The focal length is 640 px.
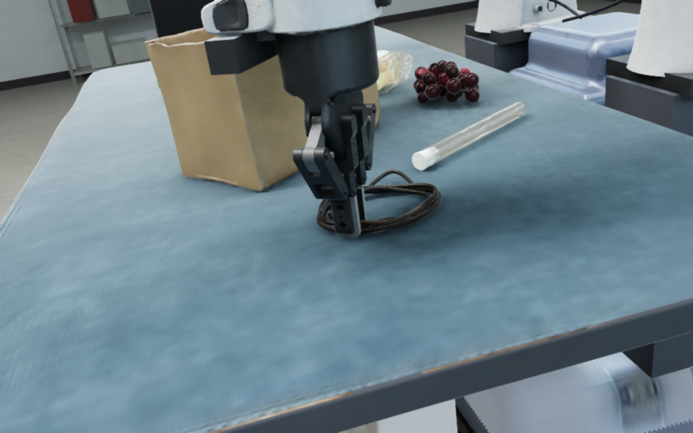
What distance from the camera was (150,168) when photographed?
2.608 feet

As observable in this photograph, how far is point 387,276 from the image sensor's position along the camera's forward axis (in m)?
0.478

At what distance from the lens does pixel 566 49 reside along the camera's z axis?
108.6 cm

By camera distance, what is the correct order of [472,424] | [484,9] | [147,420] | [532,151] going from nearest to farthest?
[147,420], [532,151], [472,424], [484,9]

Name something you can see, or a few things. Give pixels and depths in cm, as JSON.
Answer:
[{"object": "dark red grapes", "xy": [435, 80], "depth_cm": 87.6}, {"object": "clear tube", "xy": [468, 133], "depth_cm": 70.7}]

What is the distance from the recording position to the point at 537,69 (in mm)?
1177

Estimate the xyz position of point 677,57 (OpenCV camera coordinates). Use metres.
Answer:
(0.416, -0.199, 0.806)

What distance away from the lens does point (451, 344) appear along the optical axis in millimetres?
392

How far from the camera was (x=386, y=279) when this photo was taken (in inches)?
18.67

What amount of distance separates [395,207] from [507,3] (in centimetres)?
80.4

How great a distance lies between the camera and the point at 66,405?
38.6cm

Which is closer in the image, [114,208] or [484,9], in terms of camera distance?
[114,208]

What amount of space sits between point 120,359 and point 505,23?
1054mm

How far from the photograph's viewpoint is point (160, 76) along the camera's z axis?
2.290 ft

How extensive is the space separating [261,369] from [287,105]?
36.0 centimetres

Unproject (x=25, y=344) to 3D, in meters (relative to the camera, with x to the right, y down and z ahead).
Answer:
(-0.228, 0.091, 0.456)

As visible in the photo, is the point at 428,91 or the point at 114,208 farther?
the point at 428,91

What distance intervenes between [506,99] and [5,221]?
634 mm
